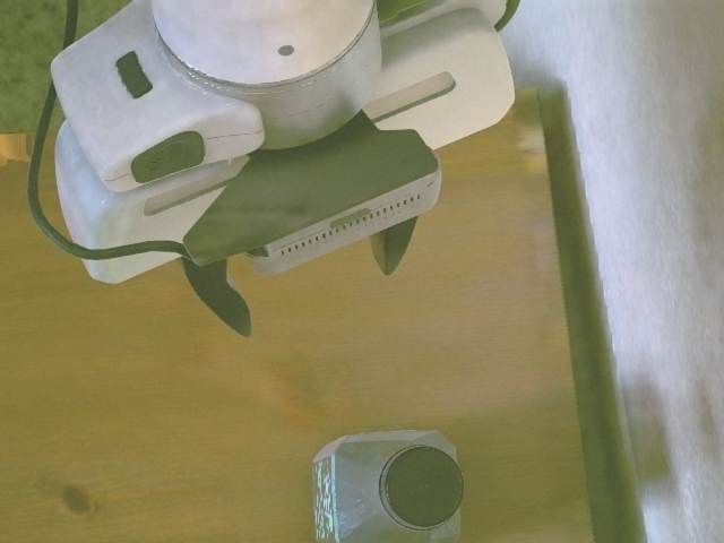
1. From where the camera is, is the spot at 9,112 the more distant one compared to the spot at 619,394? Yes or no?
yes
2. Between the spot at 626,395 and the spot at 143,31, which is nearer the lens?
the spot at 143,31
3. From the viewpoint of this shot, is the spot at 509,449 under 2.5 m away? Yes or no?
yes
